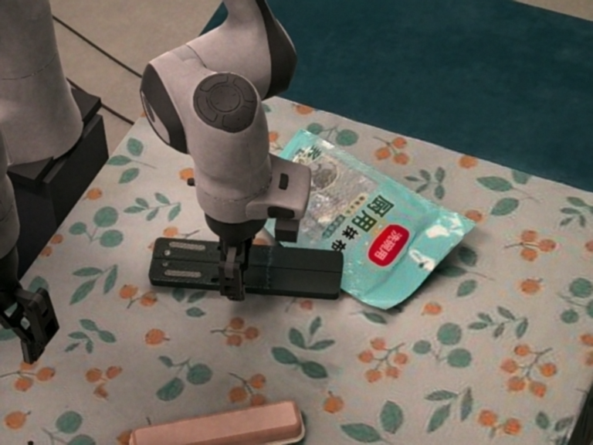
| camera-to-flat black bar at (264, 264) distance (metres) | 2.09 |
| point (224, 145) camera depth (metres) | 1.81 |
| point (306, 371) depth (metres) | 2.00 |
| depth to point (96, 310) (metres) | 2.08 |
| range point (412, 421) to point (551, 344) (metres) | 0.20 |
| viewer distance to point (572, 219) (metres) | 2.16 |
| viewer distance to point (146, 430) (metres) | 1.92 |
| point (146, 430) ↔ the flat black bar at (264, 264) distance (metres) | 0.28 |
